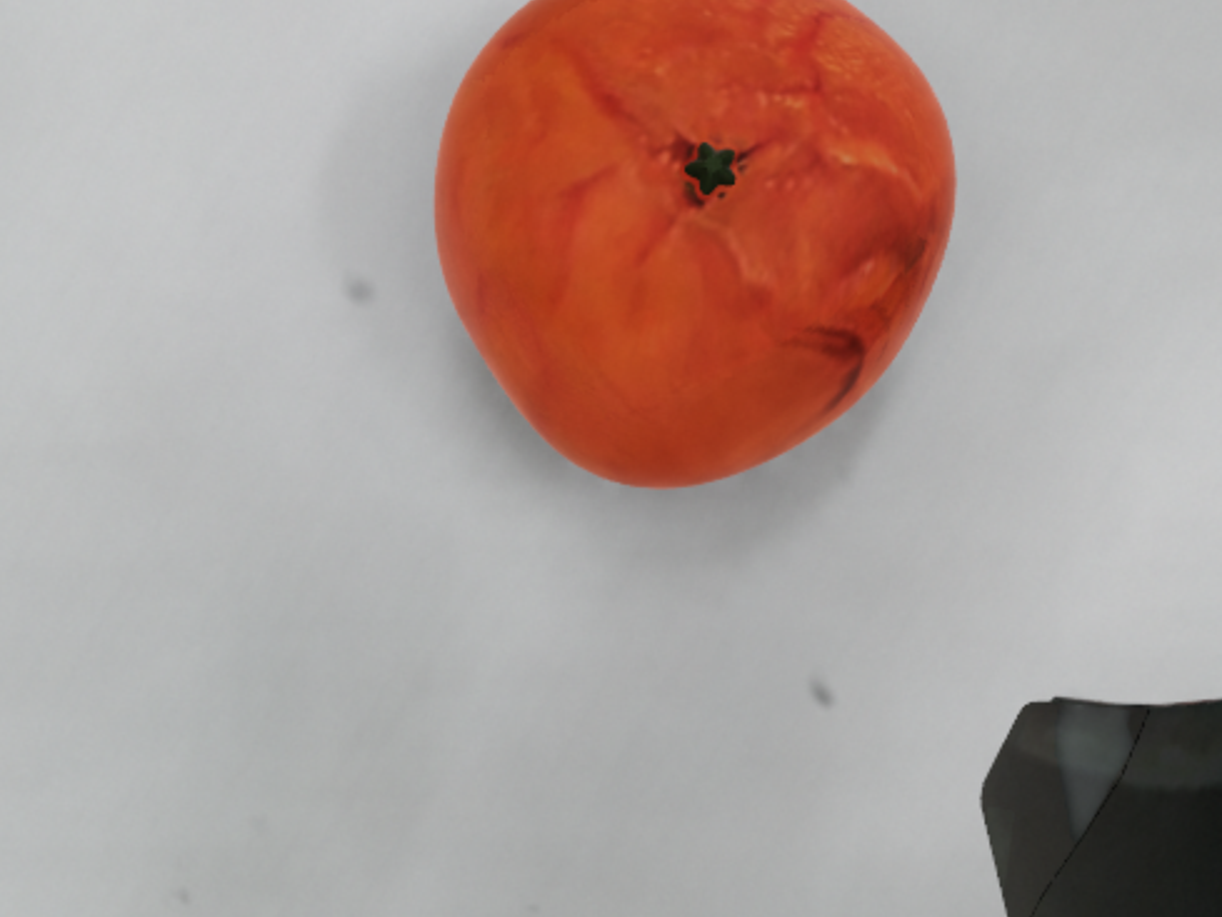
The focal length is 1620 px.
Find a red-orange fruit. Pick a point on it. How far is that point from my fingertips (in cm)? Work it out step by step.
Where the fingertips would meet: pixel (412, 662), depth ≈ 12.9 cm
Red-orange fruit: pixel (738, 303), depth ≈ 18.1 cm
Forward = object depth - fingertip depth = 18.1 - 12.9 = 5.2 cm
Right of the fingertips ≈ 3.2 cm
Down from the fingertips ≈ -3.5 cm
Distance = √(forward² + right² + down²) = √(5.2² + 3.2² + (-3.5)²) = 7.0 cm
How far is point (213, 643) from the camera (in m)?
0.25
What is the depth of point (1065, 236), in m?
0.25
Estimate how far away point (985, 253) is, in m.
0.25
